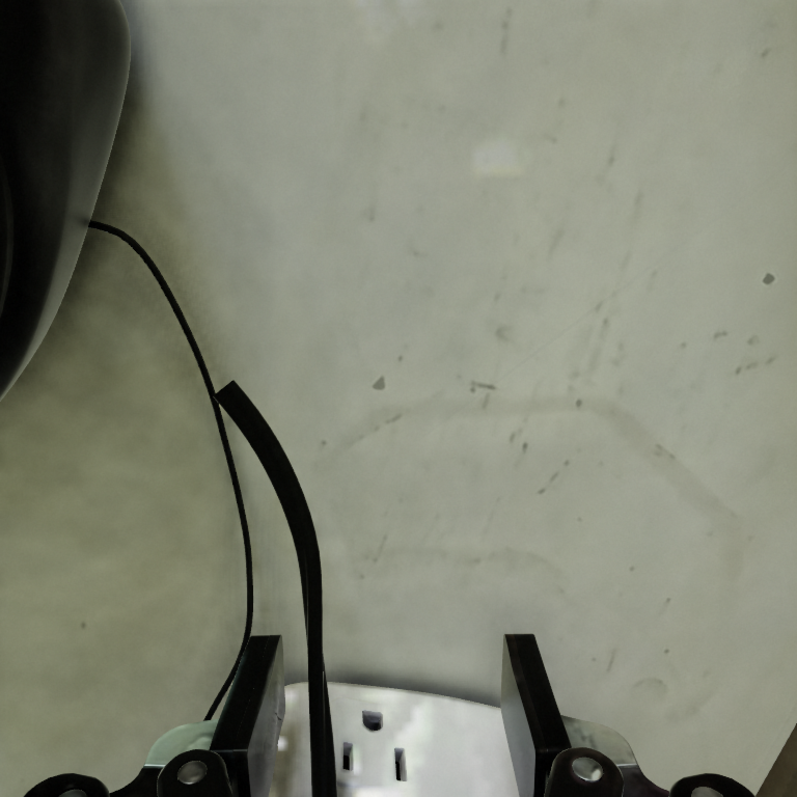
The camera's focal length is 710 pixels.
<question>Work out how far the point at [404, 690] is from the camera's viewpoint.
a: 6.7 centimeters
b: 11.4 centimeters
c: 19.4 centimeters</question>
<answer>c</answer>
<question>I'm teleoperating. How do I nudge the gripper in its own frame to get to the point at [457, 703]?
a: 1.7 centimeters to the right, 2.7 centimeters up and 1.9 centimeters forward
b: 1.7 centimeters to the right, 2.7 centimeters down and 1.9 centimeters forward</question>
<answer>b</answer>
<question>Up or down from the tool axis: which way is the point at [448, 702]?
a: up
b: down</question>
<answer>b</answer>
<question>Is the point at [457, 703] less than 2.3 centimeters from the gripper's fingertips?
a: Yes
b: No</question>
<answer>b</answer>
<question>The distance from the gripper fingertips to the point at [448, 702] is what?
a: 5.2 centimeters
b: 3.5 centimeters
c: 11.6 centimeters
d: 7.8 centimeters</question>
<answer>b</answer>
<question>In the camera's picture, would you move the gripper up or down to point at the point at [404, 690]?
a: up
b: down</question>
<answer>b</answer>
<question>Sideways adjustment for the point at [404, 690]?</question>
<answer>0.3 centimeters to the right</answer>
